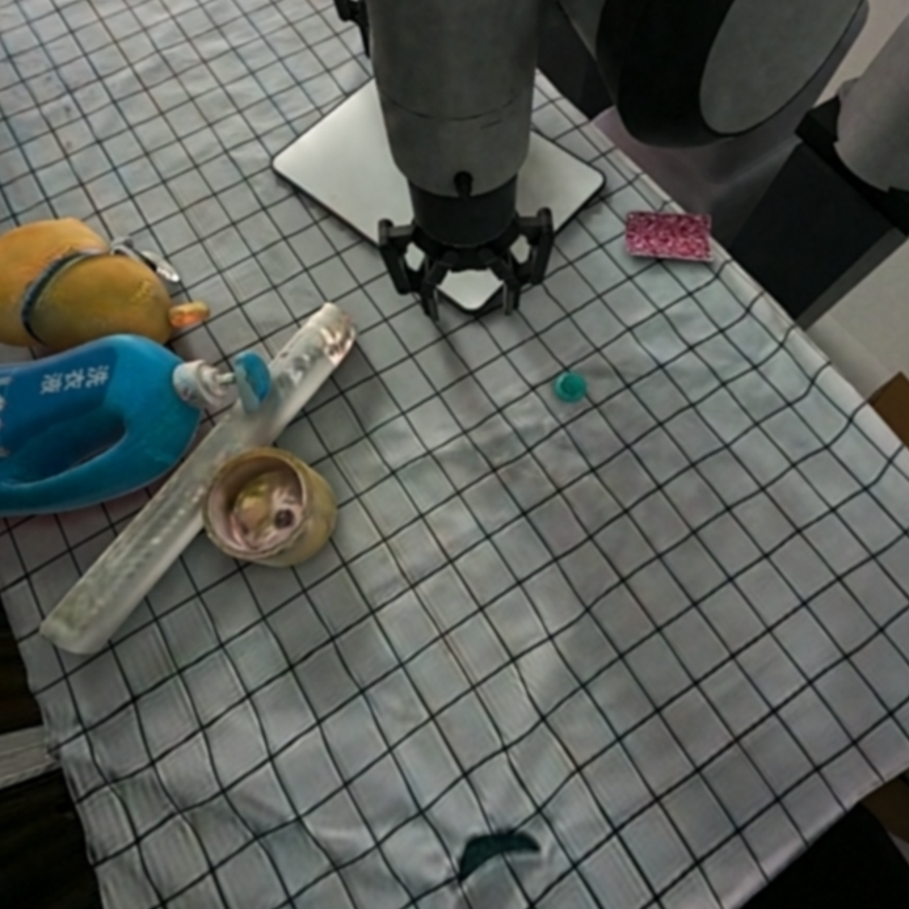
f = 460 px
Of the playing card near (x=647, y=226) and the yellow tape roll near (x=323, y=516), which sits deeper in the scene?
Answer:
the playing card
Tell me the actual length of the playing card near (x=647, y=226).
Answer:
approx. 9 cm
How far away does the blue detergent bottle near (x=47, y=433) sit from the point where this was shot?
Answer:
approx. 36 cm
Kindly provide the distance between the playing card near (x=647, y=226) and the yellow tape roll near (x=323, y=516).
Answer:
approx. 43 cm
